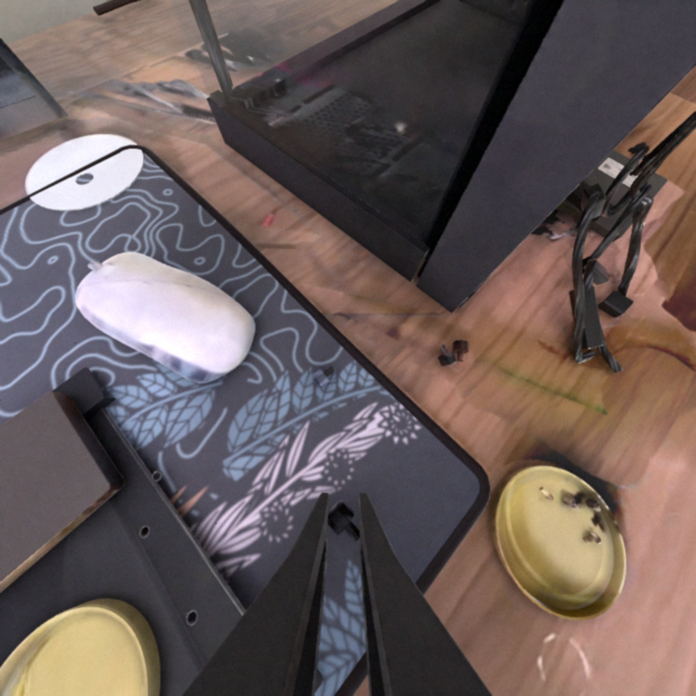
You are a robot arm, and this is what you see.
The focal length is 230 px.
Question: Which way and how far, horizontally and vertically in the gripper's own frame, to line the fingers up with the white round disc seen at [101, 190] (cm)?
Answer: 21 cm left; 16 cm up.

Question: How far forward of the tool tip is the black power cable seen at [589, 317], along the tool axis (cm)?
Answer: 8 cm.

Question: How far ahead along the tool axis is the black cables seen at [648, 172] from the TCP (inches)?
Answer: 3 in.

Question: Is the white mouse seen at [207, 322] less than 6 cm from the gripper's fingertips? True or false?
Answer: False.

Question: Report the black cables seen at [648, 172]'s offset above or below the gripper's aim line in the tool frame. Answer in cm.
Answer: 15 cm up.

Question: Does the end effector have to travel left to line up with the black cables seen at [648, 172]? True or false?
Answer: False.

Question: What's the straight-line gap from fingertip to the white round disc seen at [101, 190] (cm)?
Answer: 31 cm.

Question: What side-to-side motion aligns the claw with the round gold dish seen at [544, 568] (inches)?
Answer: 4 in right.

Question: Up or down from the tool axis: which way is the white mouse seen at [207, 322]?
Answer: Up.

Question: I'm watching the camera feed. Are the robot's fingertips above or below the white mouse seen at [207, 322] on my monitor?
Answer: Below.

